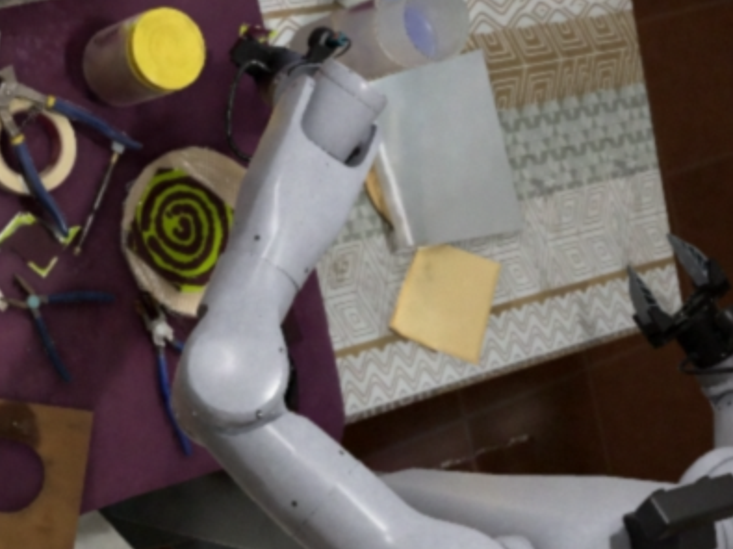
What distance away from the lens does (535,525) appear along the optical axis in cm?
142.3

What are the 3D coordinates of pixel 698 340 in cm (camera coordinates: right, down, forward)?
(41.2, 8.2, 191.7)

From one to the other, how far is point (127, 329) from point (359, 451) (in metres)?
1.143

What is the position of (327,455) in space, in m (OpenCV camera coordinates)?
(-0.035, 0.163, 1.366)

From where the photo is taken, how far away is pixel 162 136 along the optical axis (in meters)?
1.775

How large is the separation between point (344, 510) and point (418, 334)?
0.647 meters

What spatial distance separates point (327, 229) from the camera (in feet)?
4.823

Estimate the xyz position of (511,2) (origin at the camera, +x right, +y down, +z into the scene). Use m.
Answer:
(0.196, -0.369, 2.085)

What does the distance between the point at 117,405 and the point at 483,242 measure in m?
0.576

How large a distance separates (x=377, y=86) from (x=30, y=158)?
19.60 inches

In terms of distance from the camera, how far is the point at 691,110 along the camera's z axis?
131.46 inches

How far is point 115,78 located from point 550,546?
27.23 inches

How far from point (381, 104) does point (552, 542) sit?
46.1 centimetres

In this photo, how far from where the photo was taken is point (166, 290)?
5.766ft

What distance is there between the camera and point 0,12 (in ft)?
5.463

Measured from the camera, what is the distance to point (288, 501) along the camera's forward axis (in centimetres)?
135.4

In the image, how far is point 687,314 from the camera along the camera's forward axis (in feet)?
6.292

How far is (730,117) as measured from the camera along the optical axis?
11.178 feet
